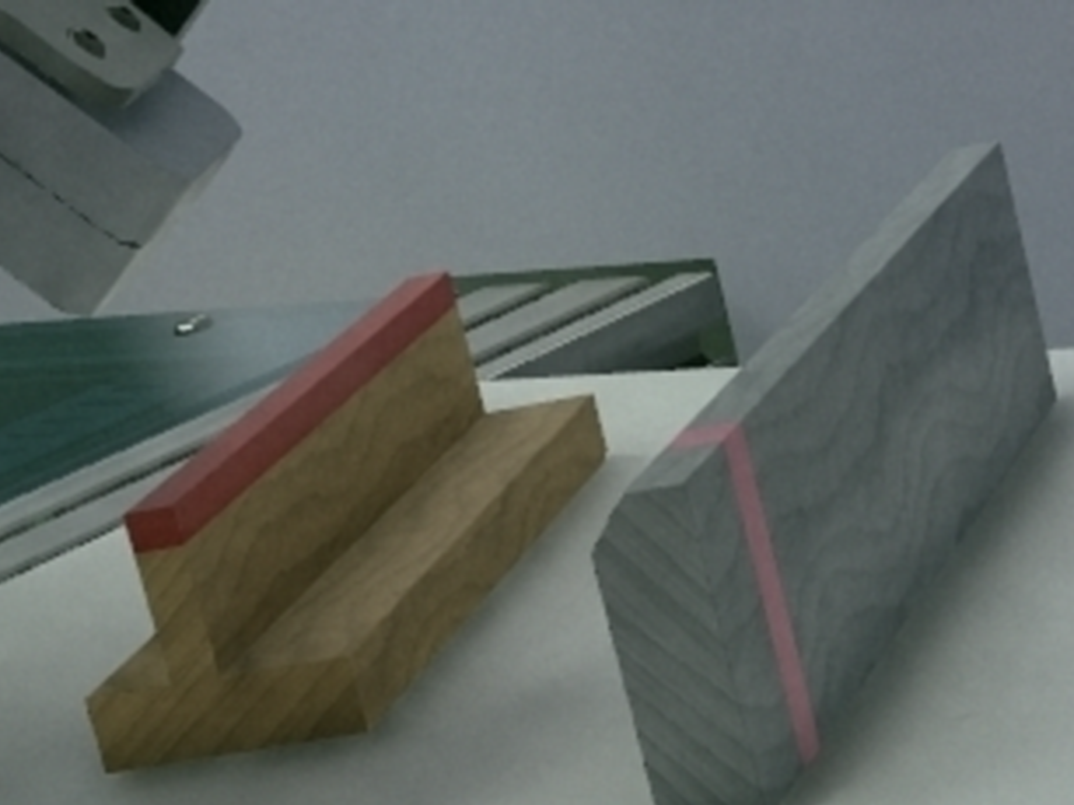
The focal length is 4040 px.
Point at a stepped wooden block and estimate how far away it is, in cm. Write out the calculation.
Position in the image: (267, 638)
Endpoints: (200, 451), (433, 655)
Apparent size = sqrt((433 - 200)^2 + (655 - 451)^2) = 310 px
Actual size: about 4.6 cm
Distance = focal length * actual size / apparent size = 4040 * 4.6 / 310 = 59.9 cm
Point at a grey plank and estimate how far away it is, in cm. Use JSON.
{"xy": [743, 698], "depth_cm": 49.0}
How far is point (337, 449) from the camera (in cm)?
63.7
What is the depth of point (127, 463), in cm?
83.1
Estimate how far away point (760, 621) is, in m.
0.501
